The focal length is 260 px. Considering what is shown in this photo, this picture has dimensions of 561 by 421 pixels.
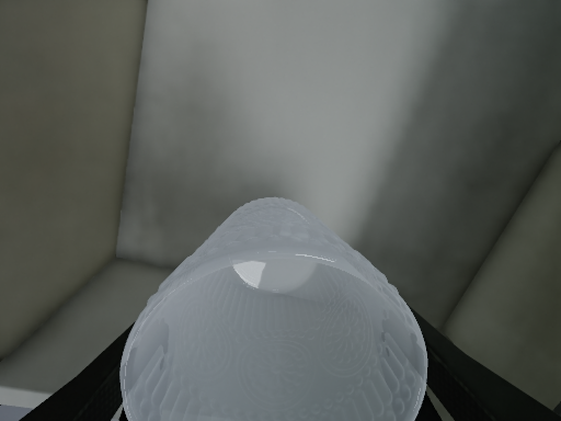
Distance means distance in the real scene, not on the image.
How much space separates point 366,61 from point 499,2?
0.10 metres

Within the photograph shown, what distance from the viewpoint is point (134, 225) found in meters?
0.22

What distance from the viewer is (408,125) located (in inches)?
8.04

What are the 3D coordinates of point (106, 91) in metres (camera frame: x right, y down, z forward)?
(-0.103, -0.071, 0.152)

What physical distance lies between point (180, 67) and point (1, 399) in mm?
208

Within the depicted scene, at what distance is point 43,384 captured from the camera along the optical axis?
0.12m

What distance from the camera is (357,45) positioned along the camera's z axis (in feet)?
0.60

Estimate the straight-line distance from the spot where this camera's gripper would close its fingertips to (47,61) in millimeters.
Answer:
138

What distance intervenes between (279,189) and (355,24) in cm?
12.9

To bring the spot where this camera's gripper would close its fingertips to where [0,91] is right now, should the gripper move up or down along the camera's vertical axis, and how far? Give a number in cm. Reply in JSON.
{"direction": "up", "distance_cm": 7.8}

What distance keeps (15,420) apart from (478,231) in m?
0.96

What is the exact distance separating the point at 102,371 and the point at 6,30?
117mm

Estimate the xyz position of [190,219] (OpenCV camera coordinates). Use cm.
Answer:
(-7.7, 0.8, 21.8)

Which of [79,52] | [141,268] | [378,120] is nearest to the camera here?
[79,52]

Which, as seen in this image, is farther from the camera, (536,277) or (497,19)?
(536,277)

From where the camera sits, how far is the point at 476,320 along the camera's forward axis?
0.24 meters

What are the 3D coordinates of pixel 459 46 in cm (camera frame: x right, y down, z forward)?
(13.2, -12.1, 18.8)

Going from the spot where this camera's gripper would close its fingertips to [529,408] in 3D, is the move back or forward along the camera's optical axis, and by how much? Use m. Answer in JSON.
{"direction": "back", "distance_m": 0.049}

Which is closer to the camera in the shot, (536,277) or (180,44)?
(180,44)

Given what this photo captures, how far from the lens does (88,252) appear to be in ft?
0.59

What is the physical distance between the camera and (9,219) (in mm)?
110

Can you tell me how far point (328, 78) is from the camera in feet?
0.62

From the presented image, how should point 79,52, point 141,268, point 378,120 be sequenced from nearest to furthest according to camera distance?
point 79,52
point 378,120
point 141,268

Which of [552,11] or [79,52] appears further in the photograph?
[552,11]

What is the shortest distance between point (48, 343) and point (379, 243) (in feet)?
0.80

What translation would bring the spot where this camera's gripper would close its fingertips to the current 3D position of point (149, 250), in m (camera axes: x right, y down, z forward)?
(-0.113, 0.000, 0.127)

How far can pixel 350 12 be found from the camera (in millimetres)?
177
